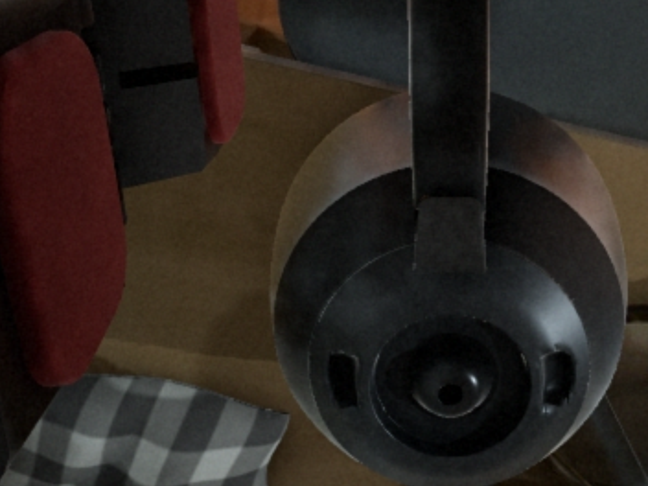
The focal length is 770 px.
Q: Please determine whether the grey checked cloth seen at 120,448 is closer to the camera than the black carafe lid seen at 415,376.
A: No.
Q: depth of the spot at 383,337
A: The spot at 383,337 has a depth from the camera of 0.233 meters.
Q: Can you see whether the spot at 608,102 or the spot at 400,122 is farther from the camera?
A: Seen from the camera, of the spot at 608,102 and the spot at 400,122 the further one is the spot at 608,102.
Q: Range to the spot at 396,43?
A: The range from the camera to the spot at 396,43 is 0.589 meters.
